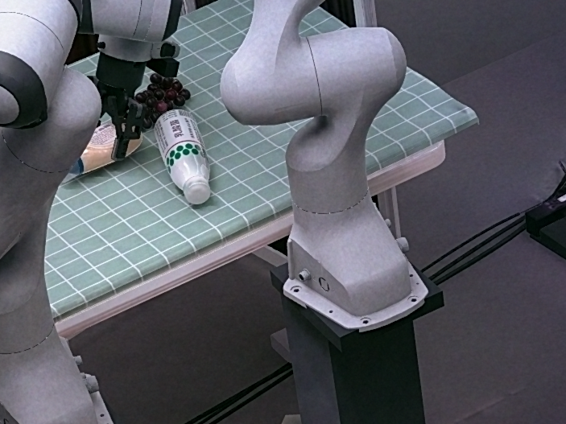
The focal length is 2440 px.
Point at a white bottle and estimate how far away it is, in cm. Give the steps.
Pixel: (179, 137)
Edge pixels: (161, 155), (202, 141)
Size in the image = sqrt((202 - 161)**2 + (155 - 141)**2) = 43 px
Real size ~ 7.0 cm
Distance from the camera = focal length * real size / size in the image = 2440 * 7.0 / 43 = 397.2 cm
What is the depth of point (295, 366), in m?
3.688
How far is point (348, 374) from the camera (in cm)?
356.8
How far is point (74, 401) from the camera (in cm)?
329.9
